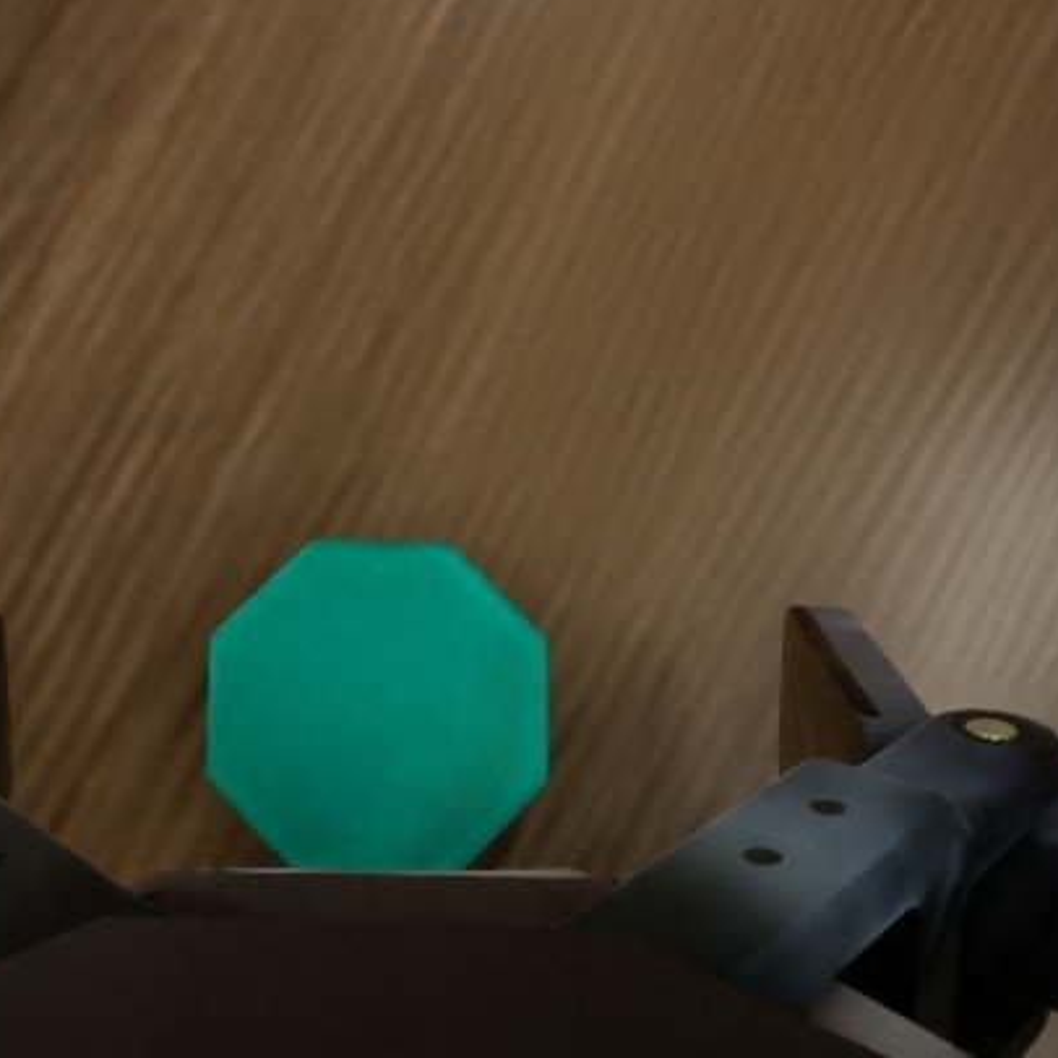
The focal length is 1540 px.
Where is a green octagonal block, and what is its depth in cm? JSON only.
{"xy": [428, 710], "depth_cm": 16.9}
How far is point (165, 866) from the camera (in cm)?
20.5
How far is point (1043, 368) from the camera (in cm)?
22.0
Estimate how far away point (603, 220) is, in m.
0.225
